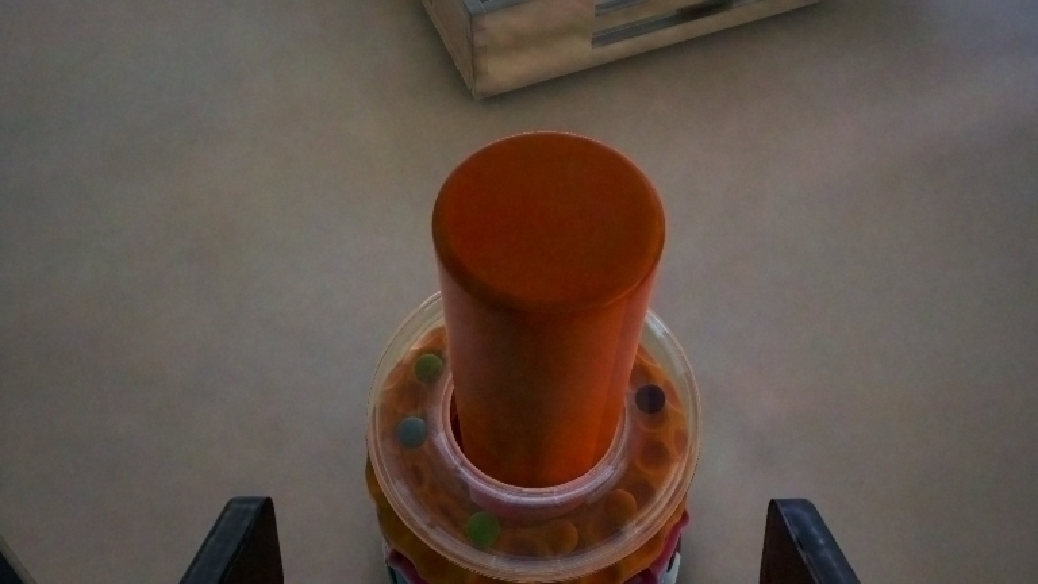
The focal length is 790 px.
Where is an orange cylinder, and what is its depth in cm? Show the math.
Location: (556, 365)
Edges: (444, 323), (651, 293)
Apparent size = √((651 − 444)² + (323 − 293)²) = 209 px
Physical size ≈ 3.8 cm
Distance = focal length × physical size / apparent size = 790 × 3.8 / 209 = 14.4 cm
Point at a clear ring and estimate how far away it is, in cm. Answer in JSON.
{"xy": [650, 433], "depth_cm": 18.5}
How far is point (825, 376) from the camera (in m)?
0.332
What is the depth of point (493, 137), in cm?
40.5
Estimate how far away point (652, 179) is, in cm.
39.0
